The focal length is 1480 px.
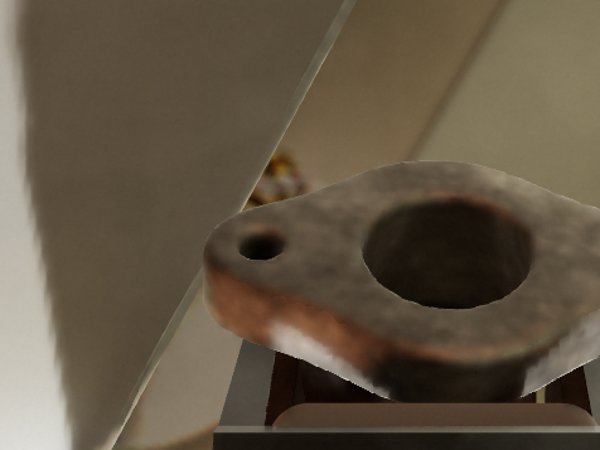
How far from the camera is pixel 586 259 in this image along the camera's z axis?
16.1 cm

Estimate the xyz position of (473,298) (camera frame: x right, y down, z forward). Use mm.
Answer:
(21, 9, 177)

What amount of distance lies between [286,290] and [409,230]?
0.02 meters

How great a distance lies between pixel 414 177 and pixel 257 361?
0.03m

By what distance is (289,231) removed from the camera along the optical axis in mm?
163

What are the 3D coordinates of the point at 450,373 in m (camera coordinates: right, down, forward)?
(0.015, 0.015, 0.149)

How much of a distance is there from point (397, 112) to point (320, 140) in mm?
16

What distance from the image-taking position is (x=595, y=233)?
0.16m

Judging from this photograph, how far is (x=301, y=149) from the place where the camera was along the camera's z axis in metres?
0.29

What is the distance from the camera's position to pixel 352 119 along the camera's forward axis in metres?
0.29

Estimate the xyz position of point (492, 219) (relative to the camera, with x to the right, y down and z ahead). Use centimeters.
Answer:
(2.2, -0.1, 16.9)

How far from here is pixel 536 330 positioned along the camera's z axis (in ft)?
0.50

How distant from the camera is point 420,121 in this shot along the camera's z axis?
0.953 feet

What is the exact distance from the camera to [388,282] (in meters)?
0.17

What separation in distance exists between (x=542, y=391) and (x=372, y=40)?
0.09 m

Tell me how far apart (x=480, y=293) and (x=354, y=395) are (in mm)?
22

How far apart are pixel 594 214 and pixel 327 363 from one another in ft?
0.12

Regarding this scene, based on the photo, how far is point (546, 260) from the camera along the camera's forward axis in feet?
0.52
